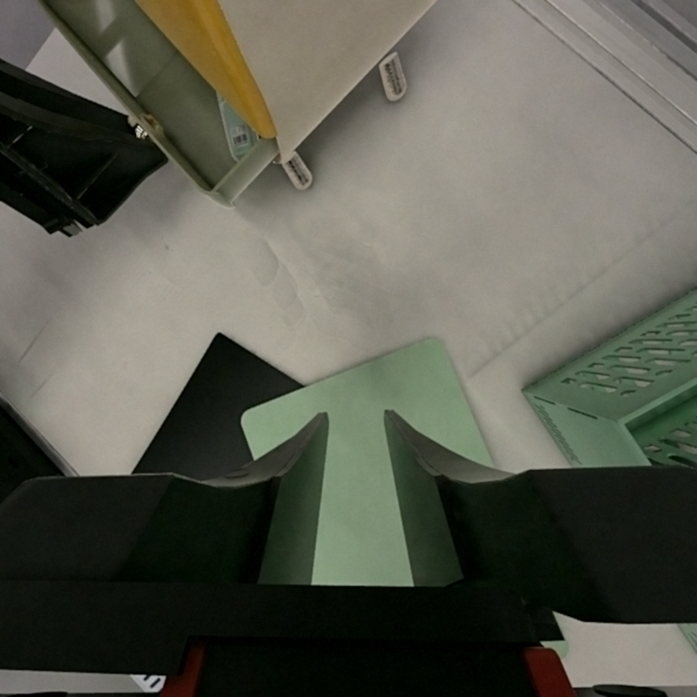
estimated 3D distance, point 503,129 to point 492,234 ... 99 millimetres
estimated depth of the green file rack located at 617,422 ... 142 millimetres
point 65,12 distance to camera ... 186 millimetres
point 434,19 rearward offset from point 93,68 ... 73 millimetres
